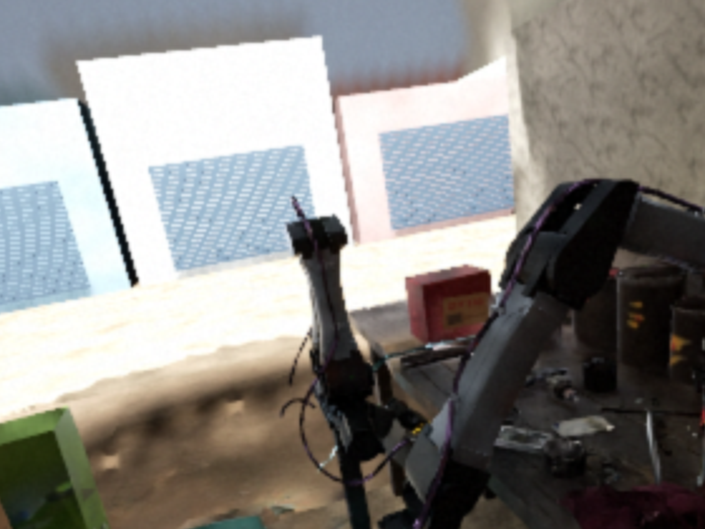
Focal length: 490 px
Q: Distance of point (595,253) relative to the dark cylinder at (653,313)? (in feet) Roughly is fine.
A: 2 feet
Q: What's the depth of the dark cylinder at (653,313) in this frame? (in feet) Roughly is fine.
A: 3 feet
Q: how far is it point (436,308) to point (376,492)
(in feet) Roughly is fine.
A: 3 feet
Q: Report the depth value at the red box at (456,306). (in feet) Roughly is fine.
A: 4 feet
